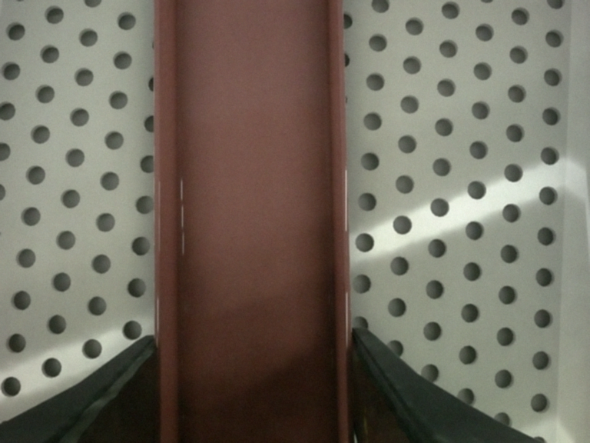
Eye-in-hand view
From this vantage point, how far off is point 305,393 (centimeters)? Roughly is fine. 15 centimetres
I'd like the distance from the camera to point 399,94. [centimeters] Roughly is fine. 17 centimetres
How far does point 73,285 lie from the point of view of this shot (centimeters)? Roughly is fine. 16 centimetres
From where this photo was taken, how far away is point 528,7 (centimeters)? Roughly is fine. 18 centimetres
